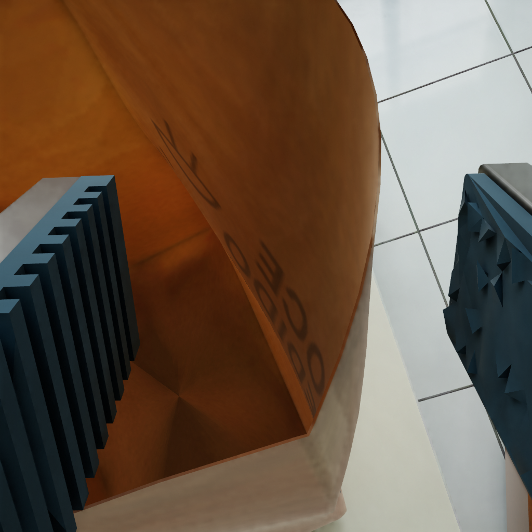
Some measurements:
Which gripper-frame move puts the fingers right at the spot at pixel x=242, y=382? Answer in centimeters.
=> 1.5 centimetres left, then 17.2 centimetres down, then 20.0 centimetres forward
distance from fingertips to the spot at pixel x=338, y=21? Answer in centimeters.
=> about 3.2 centimetres
I need the approach-axis distance from the fingertips to the spot at pixel x=301, y=219. Answer in centimeters.
=> about 5.3 centimetres
side-to-side offset of the spot at pixel x=301, y=219 from fingertips
Answer in centimeters.
=> 0.5 centimetres right
